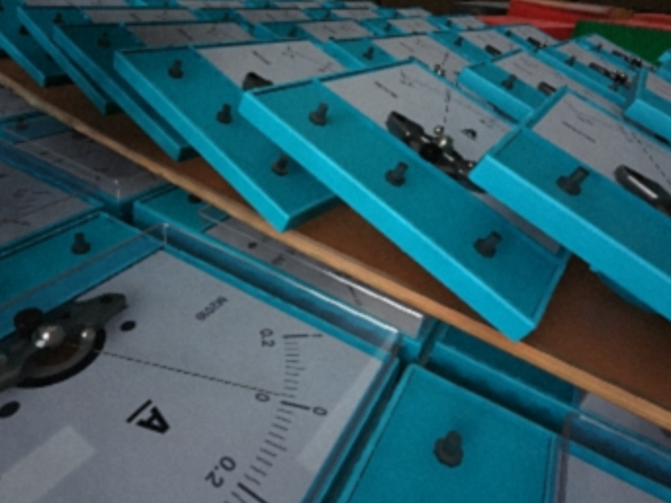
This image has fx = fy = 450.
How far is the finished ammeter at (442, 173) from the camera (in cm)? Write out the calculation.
True size ~ 9.6 cm
Opposite edges: (324, 74), (562, 273)
Size in the image = sqrt((562 - 324)**2 + (273 - 74)**2) = 310 px
Distance from the camera = focal length * true size / size in the image = 450 * 9.6 / 310 = 13.9 cm
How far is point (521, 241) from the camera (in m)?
0.123
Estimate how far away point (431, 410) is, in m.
0.100
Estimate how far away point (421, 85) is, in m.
0.187
